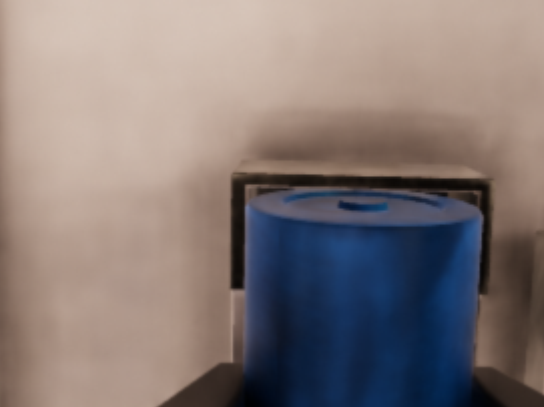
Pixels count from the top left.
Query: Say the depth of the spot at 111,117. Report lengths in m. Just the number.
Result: 0.130
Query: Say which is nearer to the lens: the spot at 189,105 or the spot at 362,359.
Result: spot at 362,359
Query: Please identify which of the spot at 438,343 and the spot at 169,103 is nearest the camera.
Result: spot at 438,343
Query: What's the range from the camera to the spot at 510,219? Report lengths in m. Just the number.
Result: 0.131
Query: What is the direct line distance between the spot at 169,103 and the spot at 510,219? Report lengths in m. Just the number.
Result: 0.063
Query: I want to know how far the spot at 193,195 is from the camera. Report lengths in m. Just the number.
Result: 0.132
